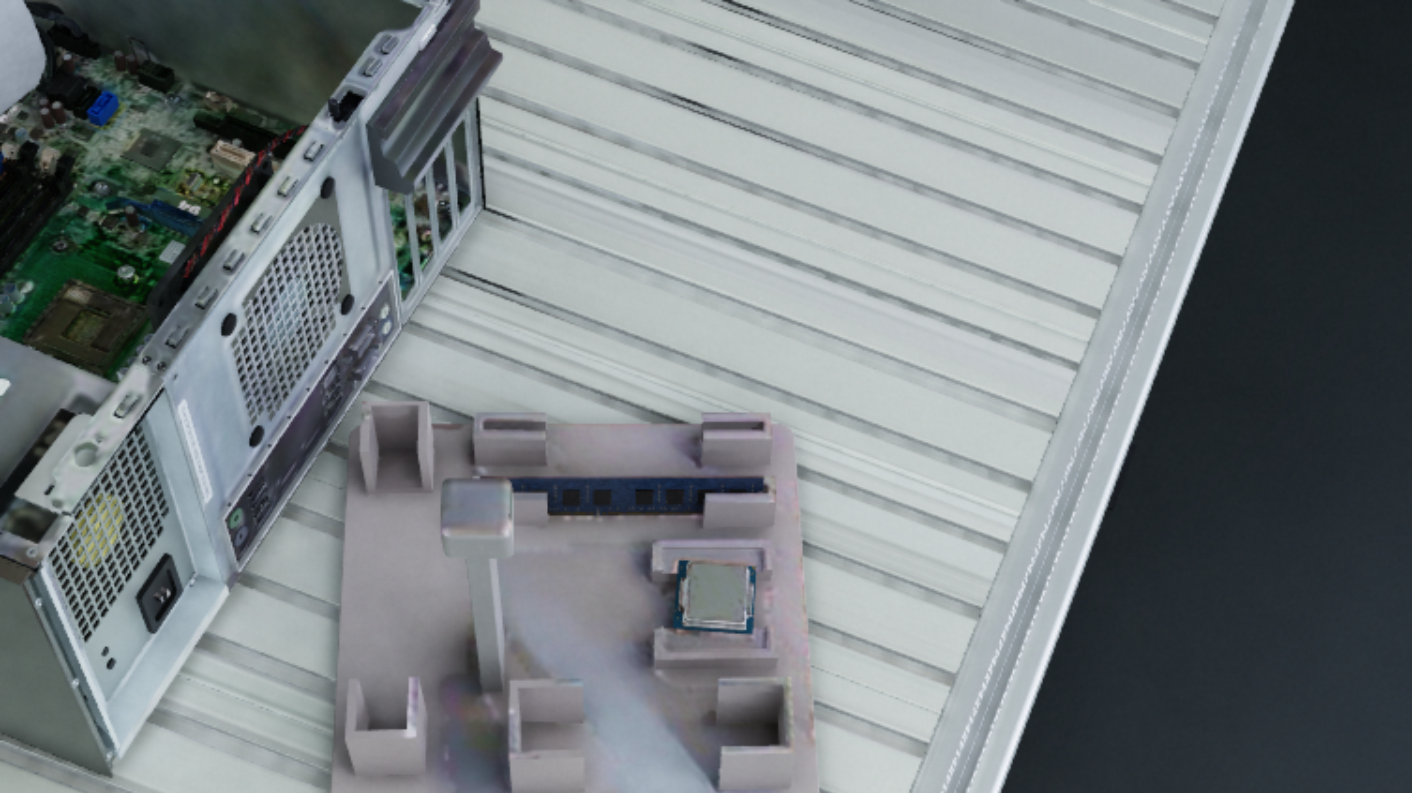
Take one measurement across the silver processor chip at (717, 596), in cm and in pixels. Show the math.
Actual span ≈ 3.7 cm
Edges: (675, 594), (753, 599)
Span in the image = sqrt((753 - 675)^2 + (599 - 594)^2) = 78 px
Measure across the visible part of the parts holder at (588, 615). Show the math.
Actual span ≈ 21.6 cm
Edges: (339, 615), (805, 615)
Span in the image = 805 - 339 = 466 px
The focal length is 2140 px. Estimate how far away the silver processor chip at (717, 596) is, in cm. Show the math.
Distance = focal length * actual span / span in the image = 2140 * 3.7 / 78 = 101.5 cm
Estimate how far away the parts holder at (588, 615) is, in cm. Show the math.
Distance = focal length * actual span / span in the image = 2140 * 21.6 / 466 = 99.2 cm
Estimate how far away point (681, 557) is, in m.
1.021
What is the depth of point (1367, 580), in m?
2.053
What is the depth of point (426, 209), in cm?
110.4
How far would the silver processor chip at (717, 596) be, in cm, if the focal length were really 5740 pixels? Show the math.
Distance = focal length * actual span / span in the image = 5740 * 3.7 / 78 = 272.3 cm
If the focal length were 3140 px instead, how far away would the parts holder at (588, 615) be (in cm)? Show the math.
Distance = focal length * actual span / span in the image = 3140 * 21.6 / 466 = 145.5 cm
